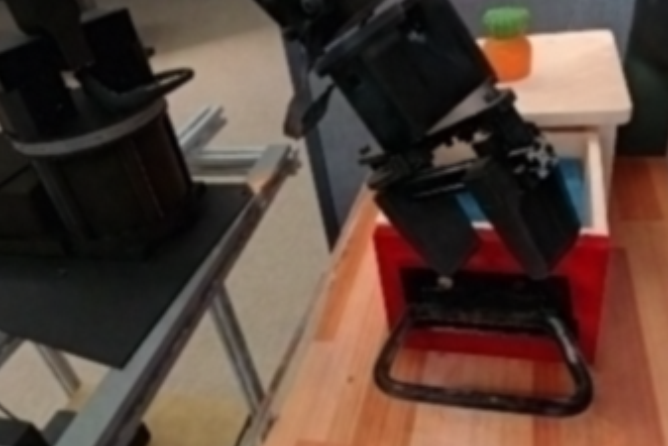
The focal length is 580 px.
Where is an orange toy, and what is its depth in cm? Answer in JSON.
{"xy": [506, 38], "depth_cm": 39.3}
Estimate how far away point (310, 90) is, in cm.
65.1
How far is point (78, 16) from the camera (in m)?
0.328
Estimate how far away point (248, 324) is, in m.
1.182
